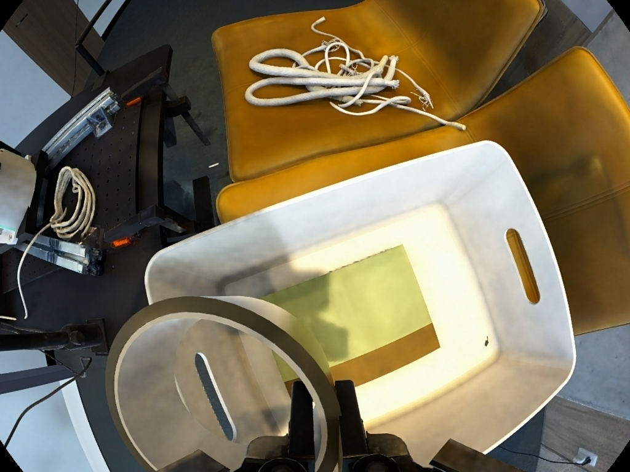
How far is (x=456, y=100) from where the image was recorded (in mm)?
357

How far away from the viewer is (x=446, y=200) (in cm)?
34.6

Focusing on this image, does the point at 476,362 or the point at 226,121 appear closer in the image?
the point at 476,362

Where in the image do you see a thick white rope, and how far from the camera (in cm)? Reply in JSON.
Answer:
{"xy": [301, 72], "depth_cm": 39.7}

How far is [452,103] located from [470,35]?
0.133 meters

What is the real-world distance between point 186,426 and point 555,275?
0.340m

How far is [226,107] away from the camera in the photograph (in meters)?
0.429

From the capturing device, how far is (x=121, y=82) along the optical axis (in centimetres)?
38.0

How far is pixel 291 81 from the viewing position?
412mm

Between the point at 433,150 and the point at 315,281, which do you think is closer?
the point at 315,281

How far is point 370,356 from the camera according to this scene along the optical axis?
280 millimetres

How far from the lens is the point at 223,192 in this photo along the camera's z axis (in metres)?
0.352

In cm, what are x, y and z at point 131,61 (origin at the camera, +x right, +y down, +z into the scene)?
(-42.2, -40.2, 39.4)

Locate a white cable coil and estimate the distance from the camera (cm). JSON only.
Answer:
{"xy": [87, 206], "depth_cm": 30.8}

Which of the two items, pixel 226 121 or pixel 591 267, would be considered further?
pixel 226 121

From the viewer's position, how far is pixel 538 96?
21.3cm

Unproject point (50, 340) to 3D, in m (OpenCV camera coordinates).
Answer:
(-0.326, 0.129, 0.179)

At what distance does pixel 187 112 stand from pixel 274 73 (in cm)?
19.5

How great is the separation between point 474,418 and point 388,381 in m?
0.131
